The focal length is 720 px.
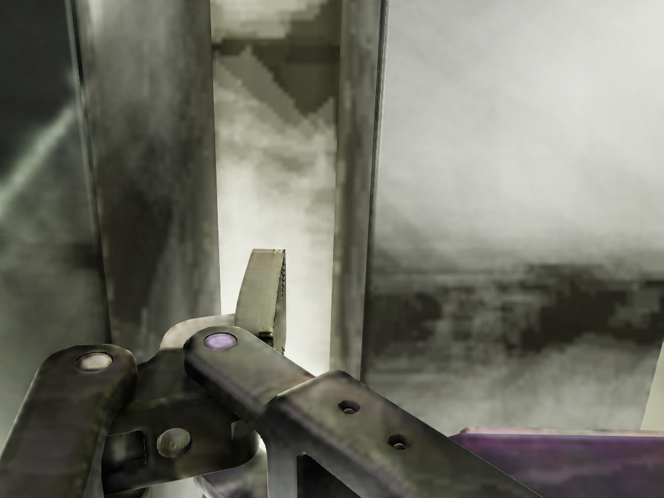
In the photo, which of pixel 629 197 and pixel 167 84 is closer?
pixel 629 197

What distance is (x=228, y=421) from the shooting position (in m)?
0.11

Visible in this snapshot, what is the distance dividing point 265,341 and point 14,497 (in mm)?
48

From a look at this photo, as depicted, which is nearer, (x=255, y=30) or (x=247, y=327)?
(x=247, y=327)

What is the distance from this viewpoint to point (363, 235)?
0.15 meters

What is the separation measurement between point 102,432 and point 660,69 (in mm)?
107

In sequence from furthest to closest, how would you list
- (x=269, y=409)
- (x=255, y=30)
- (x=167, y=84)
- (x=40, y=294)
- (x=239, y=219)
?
(x=239, y=219) → (x=255, y=30) → (x=167, y=84) → (x=40, y=294) → (x=269, y=409)

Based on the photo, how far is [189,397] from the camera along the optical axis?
109mm

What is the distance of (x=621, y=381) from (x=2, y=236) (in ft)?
0.41

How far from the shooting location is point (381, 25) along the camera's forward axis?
0.12m

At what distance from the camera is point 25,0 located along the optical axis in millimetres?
114

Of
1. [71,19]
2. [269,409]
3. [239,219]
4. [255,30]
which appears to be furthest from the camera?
[239,219]

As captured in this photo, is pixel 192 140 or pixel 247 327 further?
pixel 192 140

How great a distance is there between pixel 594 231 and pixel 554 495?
65 mm

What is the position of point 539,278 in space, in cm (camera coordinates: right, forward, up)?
(4.0, 14.1, -0.6)

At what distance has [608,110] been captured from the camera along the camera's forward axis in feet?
0.42

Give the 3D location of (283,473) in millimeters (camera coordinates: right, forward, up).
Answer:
(-6, 96, -30)

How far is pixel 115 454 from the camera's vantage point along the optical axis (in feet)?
0.36

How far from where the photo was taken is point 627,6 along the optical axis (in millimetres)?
120

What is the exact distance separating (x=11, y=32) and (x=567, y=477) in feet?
0.35

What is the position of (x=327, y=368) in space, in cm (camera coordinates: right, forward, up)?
(-0.2, 34.1, -5.7)

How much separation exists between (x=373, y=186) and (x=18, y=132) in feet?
0.21

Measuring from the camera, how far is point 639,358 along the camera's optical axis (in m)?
0.15
